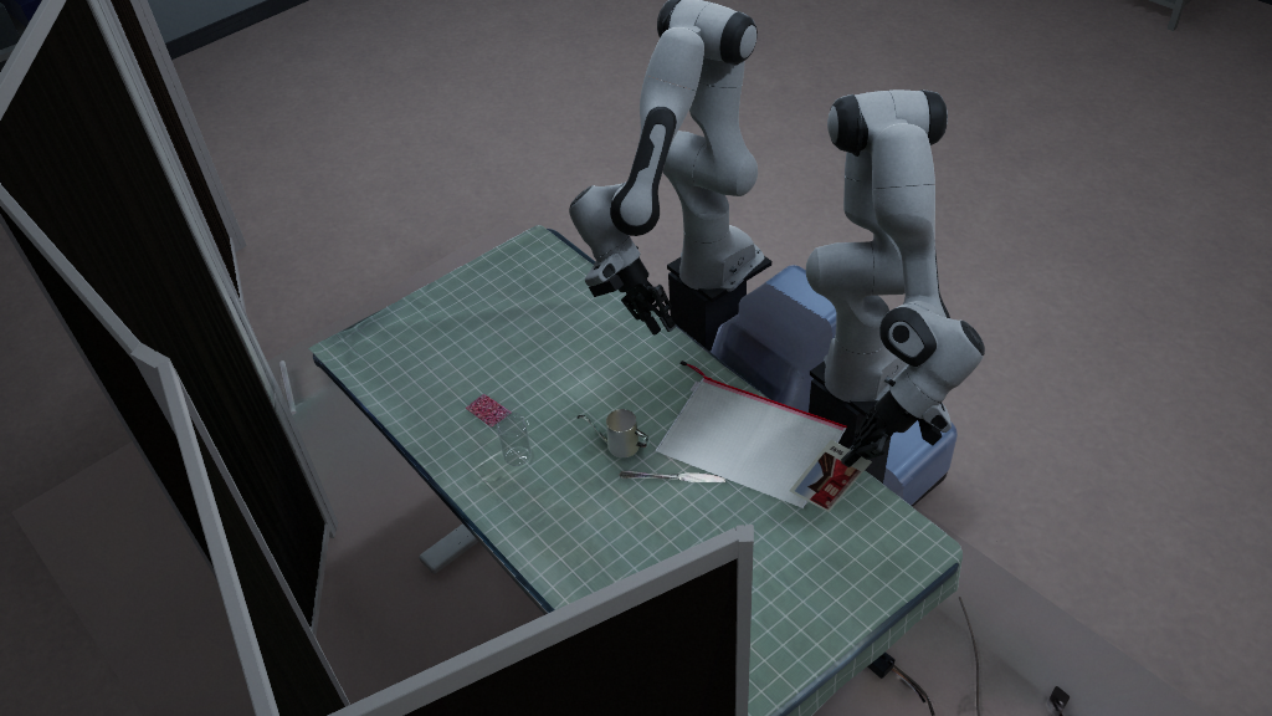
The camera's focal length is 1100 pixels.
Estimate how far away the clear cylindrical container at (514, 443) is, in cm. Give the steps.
Physical span ≈ 11.2 cm
Opposite edges: (509, 416), (519, 465)
Apparent span = √((519 - 509)² + (465 - 416)²) = 50 px
Distance from the camera = focal length × physical span / apparent span = 1100 × 11.2 / 50 = 246.4 cm
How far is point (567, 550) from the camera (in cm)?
221.4
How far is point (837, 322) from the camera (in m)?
2.336
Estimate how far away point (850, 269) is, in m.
2.189
